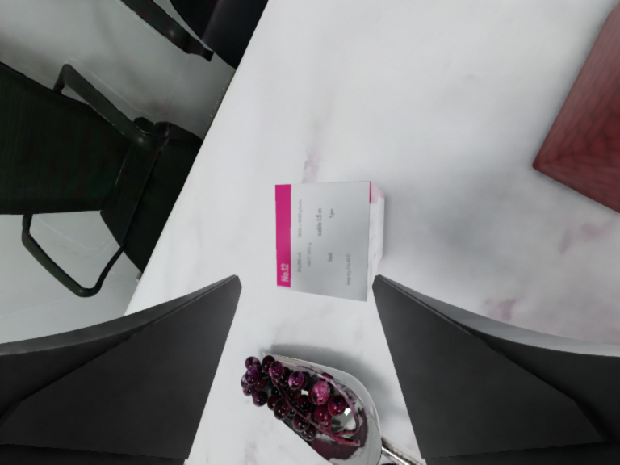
From where this photo was taken, how far away is the spot at pixel x=219, y=1?
Answer: Approximately 0.616 m
So how far is the white box at x=320, y=243 from the spot at pixel x=219, y=1?
Answer: Approximately 0.839 m
How much distance lies between the spot at pixel x=576, y=279 and the spot at pixel x=511, y=284, point to point?
Answer: Approximately 0.046 m
Can you tell how far the spot at pixel x=485, y=176 is from the camera?
Answer: Approximately 0.214 m
So how far away from us is the white box at x=320, y=243 in this picture?
Answer: Approximately 0.149 m
What depth does the camera see the spot at pixel x=511, y=284 at?
Answer: Approximately 0.217 m
Distance of the spot at pixel x=421, y=462 from the lens?
Answer: Approximately 0.213 m
